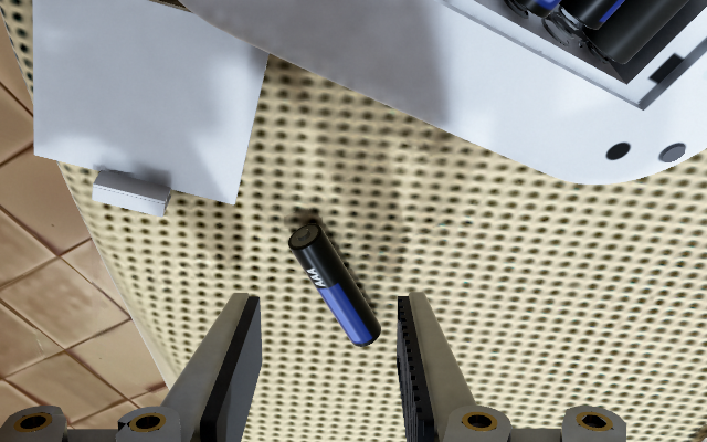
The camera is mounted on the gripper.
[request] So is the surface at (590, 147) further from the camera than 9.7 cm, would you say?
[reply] yes
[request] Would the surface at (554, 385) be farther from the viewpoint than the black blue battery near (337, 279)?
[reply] yes
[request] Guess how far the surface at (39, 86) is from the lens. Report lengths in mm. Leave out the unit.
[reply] 171
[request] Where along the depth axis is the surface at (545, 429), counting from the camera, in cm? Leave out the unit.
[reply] 12.3
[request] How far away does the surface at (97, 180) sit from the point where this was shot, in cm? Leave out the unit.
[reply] 18.2
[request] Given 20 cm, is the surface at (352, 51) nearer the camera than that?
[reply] yes
